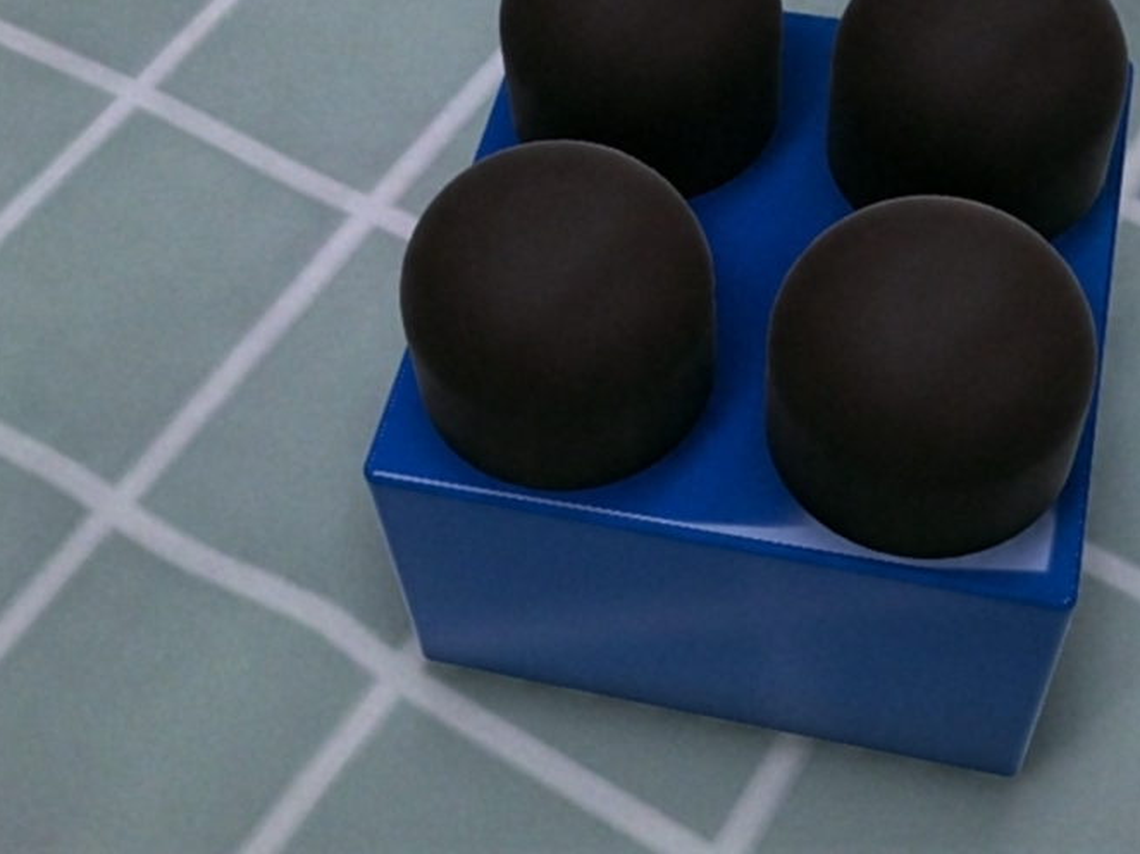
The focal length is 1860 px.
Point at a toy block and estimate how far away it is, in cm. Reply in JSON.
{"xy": [880, 420], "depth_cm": 14.2}
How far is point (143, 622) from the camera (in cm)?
19.6
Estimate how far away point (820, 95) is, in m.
0.183
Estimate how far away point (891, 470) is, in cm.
14.3
